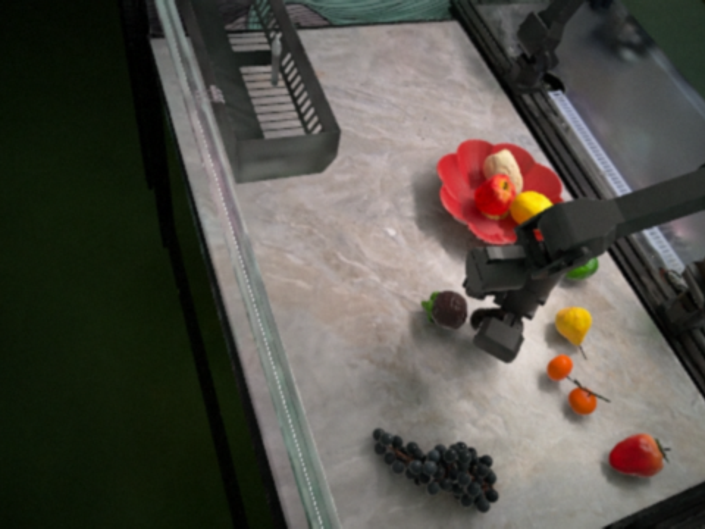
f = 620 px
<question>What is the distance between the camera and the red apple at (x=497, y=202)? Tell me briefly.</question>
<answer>The red apple at (x=497, y=202) sits about 108.1 centimetres away.</answer>
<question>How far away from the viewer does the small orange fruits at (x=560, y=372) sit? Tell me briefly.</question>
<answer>Looks like 93.6 centimetres.</answer>
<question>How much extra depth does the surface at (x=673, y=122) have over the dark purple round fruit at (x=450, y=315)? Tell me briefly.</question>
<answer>Roughly 45.0 centimetres.</answer>
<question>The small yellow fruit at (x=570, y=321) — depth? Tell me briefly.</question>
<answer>The depth is 97.7 centimetres.</answer>
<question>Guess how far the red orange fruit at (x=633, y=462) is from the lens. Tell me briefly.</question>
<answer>I'd say 87.4 centimetres.</answer>
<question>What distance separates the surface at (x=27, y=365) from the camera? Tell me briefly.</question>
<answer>Close to 161.6 centimetres.</answer>
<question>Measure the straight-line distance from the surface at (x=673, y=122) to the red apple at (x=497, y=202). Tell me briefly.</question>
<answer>The distance is about 61.7 centimetres.</answer>
